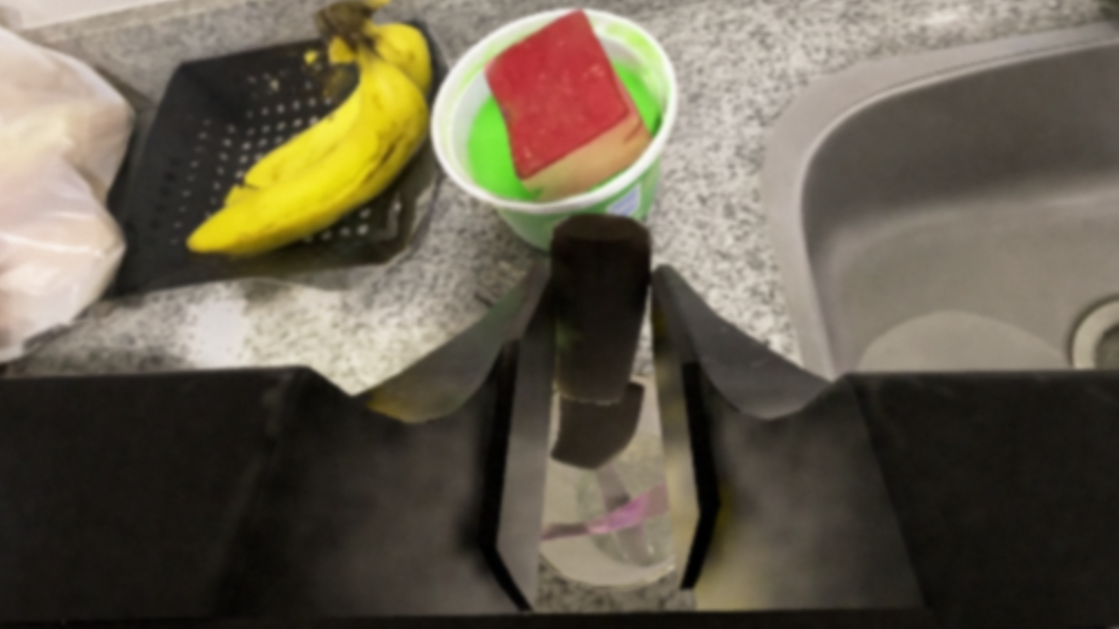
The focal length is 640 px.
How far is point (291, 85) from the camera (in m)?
0.522
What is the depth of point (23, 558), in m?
0.029
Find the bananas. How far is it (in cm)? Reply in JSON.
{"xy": [343, 172], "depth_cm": 42.2}
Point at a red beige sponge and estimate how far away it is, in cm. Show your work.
Location: (580, 132)
Endpoints: (508, 140), (619, 77)
Apparent span = sqrt((619 - 508)**2 + (140 - 77)**2) = 128 px
Real span ~ 7.2 cm
Depth = focal length * real span / apparent span = 640 * 7.2 / 128 = 36.0 cm
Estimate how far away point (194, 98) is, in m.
0.519
